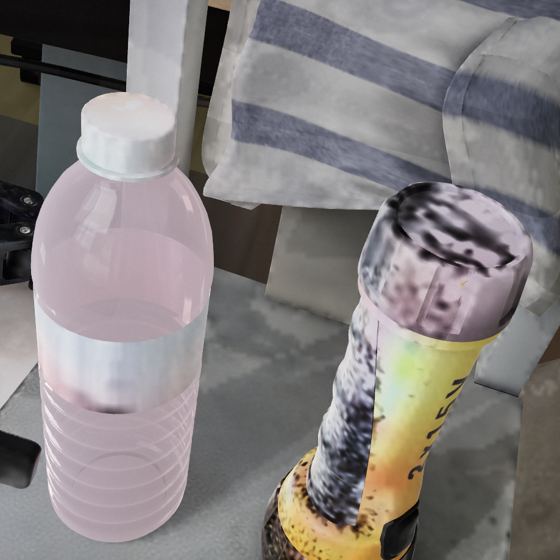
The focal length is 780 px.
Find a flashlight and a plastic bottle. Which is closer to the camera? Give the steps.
Flashlight: pixel (404, 387), depth: about 25.2 cm
Plastic bottle: pixel (139, 399), depth: about 28.1 cm
Compare the depths: 25.2 < 28.1
Closer: flashlight
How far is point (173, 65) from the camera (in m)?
0.389
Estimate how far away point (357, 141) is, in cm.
37.4
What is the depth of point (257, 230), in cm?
170.4
